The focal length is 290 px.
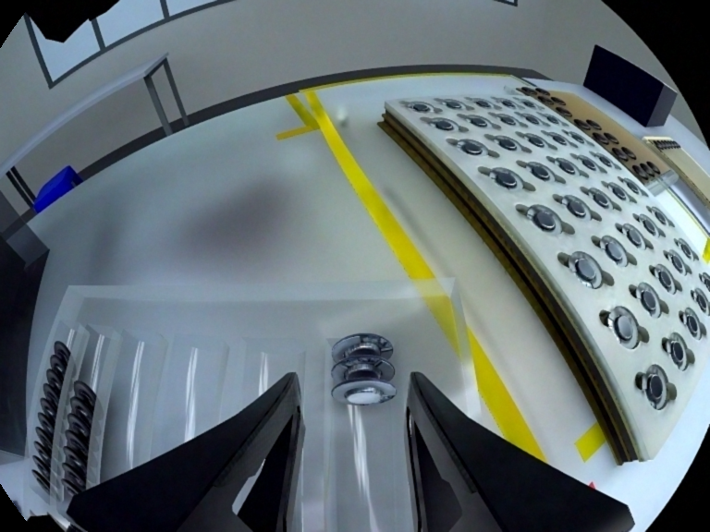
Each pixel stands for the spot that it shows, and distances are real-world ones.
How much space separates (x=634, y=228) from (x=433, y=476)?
0.923 feet

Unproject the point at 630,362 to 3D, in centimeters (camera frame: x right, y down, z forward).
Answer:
(17.0, 6.0, 11.1)

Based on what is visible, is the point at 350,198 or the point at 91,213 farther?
the point at 91,213

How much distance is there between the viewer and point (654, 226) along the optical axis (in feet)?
0.588

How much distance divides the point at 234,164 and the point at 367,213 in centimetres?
17.1

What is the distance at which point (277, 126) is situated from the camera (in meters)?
0.335

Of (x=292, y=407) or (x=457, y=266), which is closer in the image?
(x=292, y=407)

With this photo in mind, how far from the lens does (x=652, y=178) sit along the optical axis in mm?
261

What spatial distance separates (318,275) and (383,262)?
0.151 ft

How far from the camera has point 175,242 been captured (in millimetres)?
223

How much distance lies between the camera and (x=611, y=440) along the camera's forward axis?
4.23 inches

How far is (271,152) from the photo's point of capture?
0.970 ft

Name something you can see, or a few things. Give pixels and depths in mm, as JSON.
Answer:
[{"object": "dark box", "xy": [611, 78], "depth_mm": 473}, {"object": "white tray", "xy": [613, 370], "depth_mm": 111}]

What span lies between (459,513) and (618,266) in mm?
206

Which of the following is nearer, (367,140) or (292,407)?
(292,407)

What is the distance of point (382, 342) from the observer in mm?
139

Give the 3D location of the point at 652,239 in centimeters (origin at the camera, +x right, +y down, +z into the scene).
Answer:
(28.3, -2.5, 16.7)

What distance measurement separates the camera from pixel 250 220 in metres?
0.232
